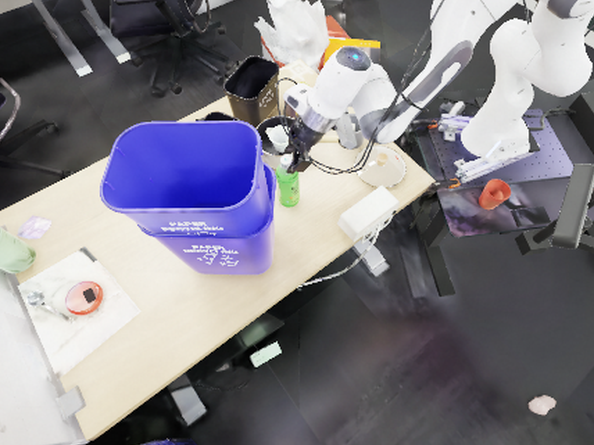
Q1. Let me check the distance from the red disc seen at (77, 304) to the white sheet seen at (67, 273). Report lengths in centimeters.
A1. 11.1 centimeters

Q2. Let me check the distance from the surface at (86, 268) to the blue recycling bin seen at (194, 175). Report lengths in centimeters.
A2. 45.6 centimeters

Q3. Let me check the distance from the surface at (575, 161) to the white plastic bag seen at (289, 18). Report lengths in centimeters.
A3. 121.5 centimeters

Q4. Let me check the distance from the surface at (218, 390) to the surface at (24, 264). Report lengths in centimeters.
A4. 90.7 centimeters

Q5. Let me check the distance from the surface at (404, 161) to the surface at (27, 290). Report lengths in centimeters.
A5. 116.0 centimeters

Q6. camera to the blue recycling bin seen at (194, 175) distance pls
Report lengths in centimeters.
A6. 88.0 centimeters

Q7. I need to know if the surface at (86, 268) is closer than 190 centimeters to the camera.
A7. Yes

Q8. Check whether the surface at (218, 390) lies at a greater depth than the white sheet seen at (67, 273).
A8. Yes

